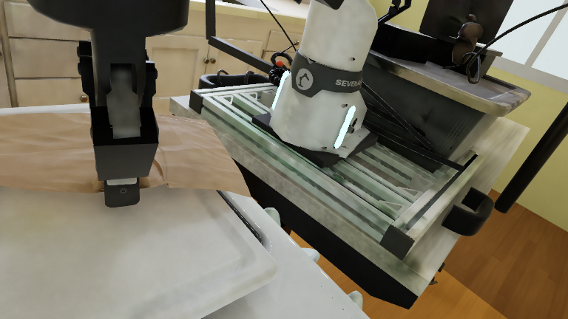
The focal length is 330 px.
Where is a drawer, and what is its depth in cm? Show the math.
Location: (51, 54)
Opposite edges: (44, 39), (44, 77)
Size in pixels = 77 - 39 = 38 px
Physical size ≈ 15.2 cm
Distance = focal length · physical size / size in pixels = 330 · 15.2 / 38 = 132.0 cm
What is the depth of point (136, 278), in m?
0.207
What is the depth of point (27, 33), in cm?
123.5
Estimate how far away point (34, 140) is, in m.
0.282
